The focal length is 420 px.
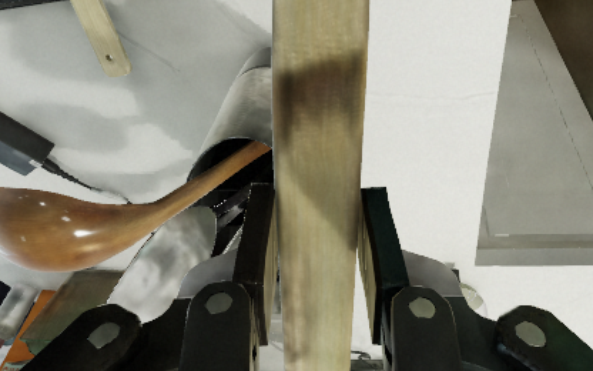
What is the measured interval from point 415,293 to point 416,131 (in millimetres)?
374

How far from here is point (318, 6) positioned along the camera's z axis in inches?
3.39

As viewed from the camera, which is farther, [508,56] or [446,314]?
[508,56]

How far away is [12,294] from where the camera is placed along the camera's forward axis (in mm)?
916

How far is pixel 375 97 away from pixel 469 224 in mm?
259

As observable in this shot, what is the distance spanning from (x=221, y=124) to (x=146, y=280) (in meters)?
0.119

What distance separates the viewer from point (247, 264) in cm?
9.5

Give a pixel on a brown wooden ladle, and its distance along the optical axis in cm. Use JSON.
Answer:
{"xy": [57, 243], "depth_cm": 25.1}

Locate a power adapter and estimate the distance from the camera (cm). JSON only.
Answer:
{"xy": [10, 150], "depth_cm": 49.8}

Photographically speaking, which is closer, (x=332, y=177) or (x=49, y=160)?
(x=332, y=177)

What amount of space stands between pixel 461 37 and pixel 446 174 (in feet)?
0.612

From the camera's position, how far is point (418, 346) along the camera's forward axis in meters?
0.076

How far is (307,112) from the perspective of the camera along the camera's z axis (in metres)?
0.101

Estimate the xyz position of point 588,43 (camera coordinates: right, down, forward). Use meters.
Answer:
(0.678, -0.329, 0.918)

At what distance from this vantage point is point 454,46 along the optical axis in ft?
1.143

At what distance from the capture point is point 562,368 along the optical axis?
0.071 metres

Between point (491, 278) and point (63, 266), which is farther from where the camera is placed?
point (491, 278)

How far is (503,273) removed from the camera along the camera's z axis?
65.6 centimetres

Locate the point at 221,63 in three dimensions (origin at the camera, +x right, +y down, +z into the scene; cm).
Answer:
(-7.0, -11.7, 39.7)
